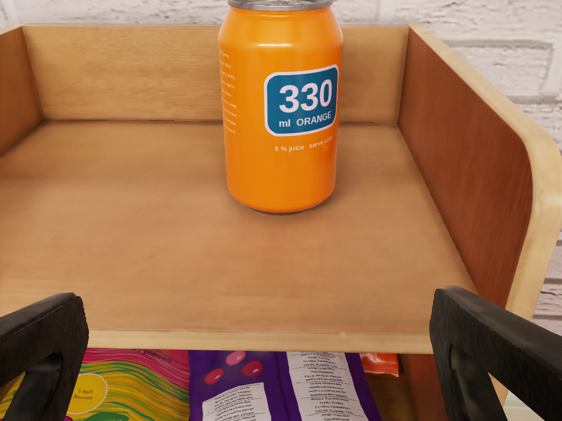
[request] Do we move right or left to line up with point (554, 13)?
[reply] Right.
[request] Do we move right or left to line up with point (309, 250)?
[reply] Right.
[request] Do we move right or left to line up with point (537, 65)?
[reply] Right.
[request] How far above or below the gripper's pointing line is point (554, 13) in the wrist camera image?
[reply] 3.5cm up.
[request] How much more forward travel do the fingers need to be level with the orange soda can at (282, 144)?
[reply] About 16.3cm.
